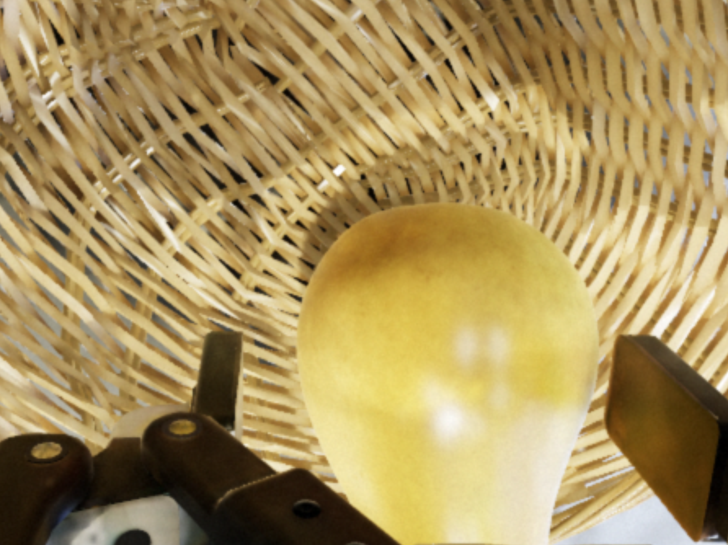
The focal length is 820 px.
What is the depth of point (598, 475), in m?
0.202
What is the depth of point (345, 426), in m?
0.166
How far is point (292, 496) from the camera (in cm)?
9.2
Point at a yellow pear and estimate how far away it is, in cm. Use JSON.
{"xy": [448, 436], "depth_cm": 15.4}
